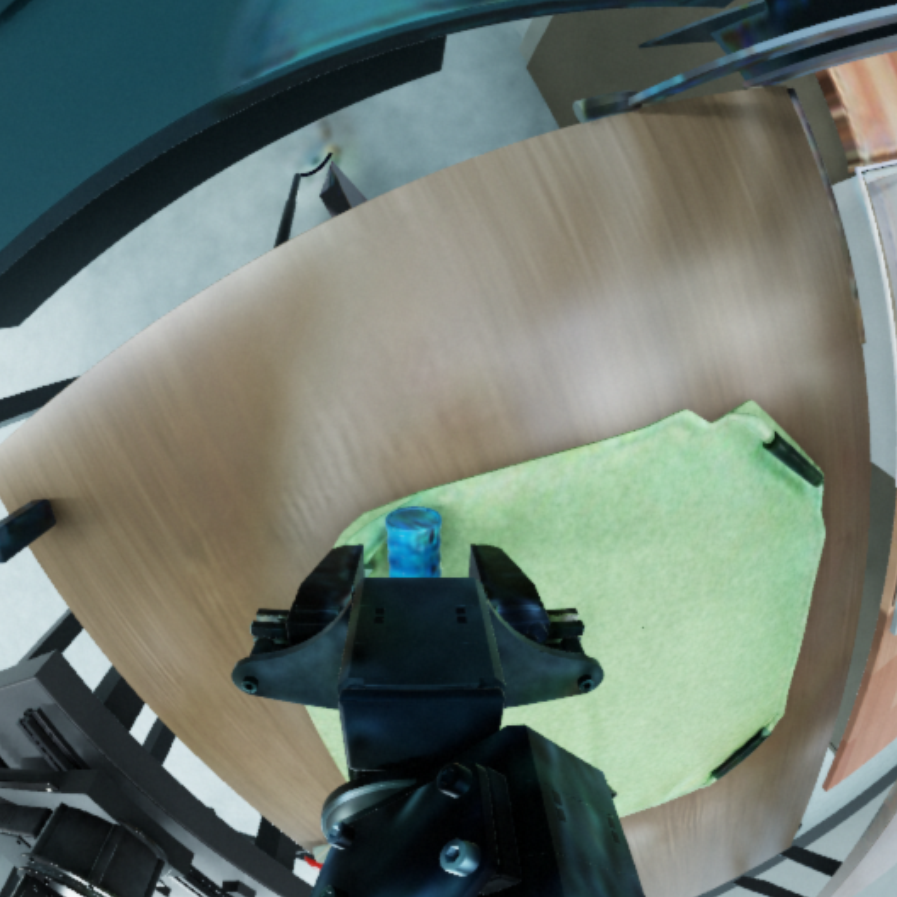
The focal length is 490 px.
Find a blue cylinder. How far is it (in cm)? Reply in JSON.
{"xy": [423, 561], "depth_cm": 18.5}
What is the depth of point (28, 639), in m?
1.143
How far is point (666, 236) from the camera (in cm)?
16.9
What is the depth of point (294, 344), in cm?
18.3
